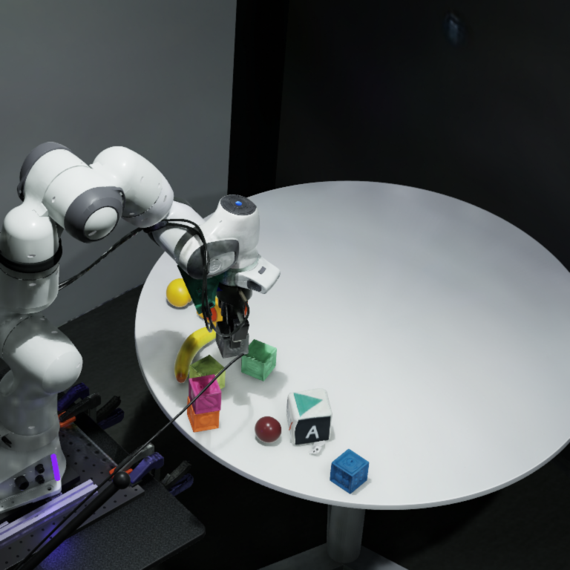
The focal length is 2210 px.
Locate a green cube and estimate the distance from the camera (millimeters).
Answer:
(265, 362), 4551 millimeters

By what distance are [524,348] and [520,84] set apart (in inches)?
25.70

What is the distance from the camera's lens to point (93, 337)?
224.71 inches

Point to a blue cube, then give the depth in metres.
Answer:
(354,471), 4.341 metres

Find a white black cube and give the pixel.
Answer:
(314, 416)

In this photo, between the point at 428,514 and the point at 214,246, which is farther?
the point at 428,514

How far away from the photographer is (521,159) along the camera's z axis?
509.9cm

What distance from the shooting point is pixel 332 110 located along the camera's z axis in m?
5.638

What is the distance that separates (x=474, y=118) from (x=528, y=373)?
78.5 centimetres

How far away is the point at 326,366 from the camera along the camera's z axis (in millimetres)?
4630

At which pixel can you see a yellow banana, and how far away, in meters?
[194, 347], 4.604 meters

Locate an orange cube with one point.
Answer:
[213,417]

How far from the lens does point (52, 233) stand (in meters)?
3.881

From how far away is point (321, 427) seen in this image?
14.541 ft

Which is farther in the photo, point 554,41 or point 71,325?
point 71,325

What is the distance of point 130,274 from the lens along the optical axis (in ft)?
19.049

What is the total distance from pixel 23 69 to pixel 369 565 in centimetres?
140.6

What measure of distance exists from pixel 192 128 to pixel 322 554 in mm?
1171

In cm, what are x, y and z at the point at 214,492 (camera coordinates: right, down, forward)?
(-17.1, 50.2, 533.9)

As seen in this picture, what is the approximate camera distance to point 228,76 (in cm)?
562.0

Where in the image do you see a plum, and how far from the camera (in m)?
[268,429], 4.424 m

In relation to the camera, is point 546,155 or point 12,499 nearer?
point 12,499

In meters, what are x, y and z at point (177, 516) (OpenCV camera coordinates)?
(-0.209, 0.449, 4.274)
